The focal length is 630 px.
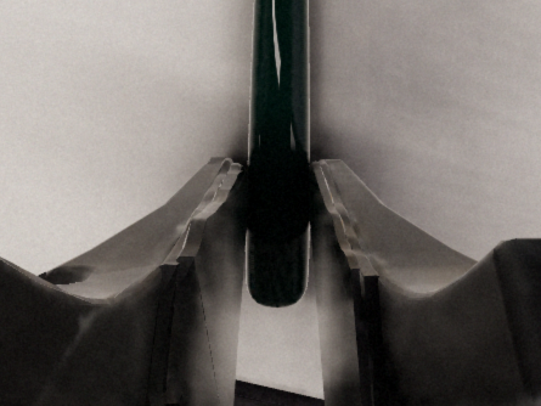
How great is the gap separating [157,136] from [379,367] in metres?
0.093

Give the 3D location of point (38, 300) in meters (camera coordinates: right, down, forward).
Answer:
(-0.015, 0.006, 0.041)

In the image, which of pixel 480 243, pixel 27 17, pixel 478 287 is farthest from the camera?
pixel 480 243

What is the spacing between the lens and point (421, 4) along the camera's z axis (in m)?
0.135

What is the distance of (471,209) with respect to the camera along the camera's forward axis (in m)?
0.160

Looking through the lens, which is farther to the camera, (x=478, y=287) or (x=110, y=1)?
(x=110, y=1)

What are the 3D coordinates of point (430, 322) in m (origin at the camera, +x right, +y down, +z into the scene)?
(0.013, 0.010, 0.052)

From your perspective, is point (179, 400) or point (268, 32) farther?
point (268, 32)

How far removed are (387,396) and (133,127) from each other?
0.321 feet

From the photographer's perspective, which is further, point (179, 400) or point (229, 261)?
point (229, 261)

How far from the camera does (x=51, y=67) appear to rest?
0.469 feet

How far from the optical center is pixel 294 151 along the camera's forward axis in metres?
0.137

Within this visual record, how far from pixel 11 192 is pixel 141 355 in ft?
0.341

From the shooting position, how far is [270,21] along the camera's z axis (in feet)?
0.408

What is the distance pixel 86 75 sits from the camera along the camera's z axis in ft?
0.472

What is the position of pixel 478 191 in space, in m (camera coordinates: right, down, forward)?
(0.053, -0.003, 0.158)

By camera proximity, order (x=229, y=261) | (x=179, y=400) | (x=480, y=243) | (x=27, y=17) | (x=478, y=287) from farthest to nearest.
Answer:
(x=480, y=243), (x=27, y=17), (x=229, y=261), (x=179, y=400), (x=478, y=287)

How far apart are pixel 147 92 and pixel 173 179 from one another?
0.074ft

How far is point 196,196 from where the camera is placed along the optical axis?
0.374 ft

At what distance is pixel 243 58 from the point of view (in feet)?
0.464

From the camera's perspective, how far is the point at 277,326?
0.591ft

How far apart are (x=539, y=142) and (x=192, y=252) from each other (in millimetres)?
104

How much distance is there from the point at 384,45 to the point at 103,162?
72 mm
